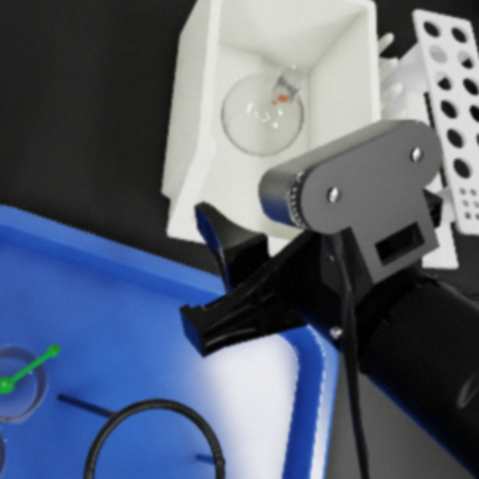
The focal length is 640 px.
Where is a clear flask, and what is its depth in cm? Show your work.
Position in the image: (282, 126)
Edges: (233, 86), (291, 144)
Apparent size = √((291 − 233)² + (144 − 86)²) = 82 px
True size ≈ 7.4 cm
Distance = focal length × true size / apparent size = 640 × 7.4 / 82 = 57.8 cm
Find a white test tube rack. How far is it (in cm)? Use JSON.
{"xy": [419, 65], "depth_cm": 66.9}
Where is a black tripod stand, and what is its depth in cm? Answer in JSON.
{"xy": [122, 415], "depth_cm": 36.1}
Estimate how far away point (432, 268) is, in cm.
64.1
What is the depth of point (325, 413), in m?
0.51
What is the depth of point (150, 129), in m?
0.59
